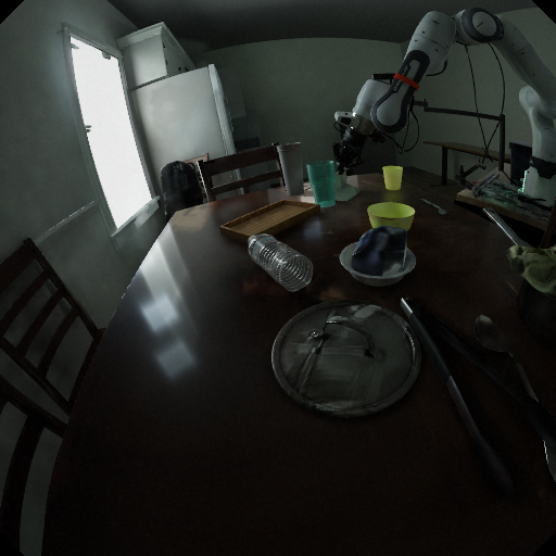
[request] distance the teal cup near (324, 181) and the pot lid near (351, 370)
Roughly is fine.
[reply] 60 centimeters
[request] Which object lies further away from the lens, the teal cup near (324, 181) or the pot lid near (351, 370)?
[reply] The teal cup
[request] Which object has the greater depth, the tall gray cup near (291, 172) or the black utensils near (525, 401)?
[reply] The tall gray cup
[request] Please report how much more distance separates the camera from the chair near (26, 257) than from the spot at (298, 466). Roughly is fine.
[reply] 43 centimeters
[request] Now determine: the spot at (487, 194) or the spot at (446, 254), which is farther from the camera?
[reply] The spot at (487, 194)
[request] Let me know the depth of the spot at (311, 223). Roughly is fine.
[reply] 69 centimeters
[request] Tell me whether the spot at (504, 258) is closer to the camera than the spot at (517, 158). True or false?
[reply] True
